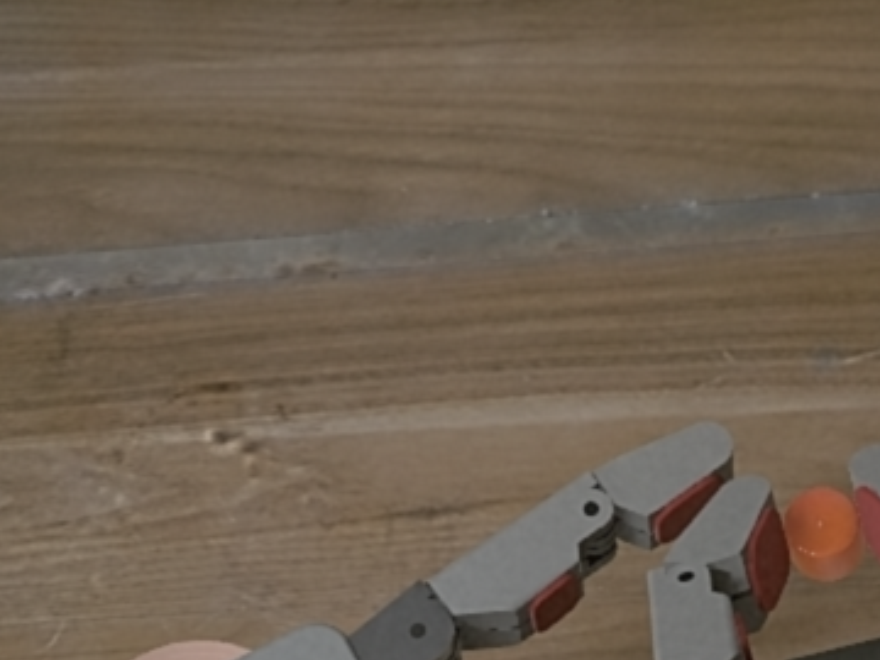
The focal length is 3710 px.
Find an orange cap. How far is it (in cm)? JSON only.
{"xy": [820, 521], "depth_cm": 130.0}
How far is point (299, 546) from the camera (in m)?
1.556
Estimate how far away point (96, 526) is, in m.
1.568
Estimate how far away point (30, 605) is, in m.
1.560
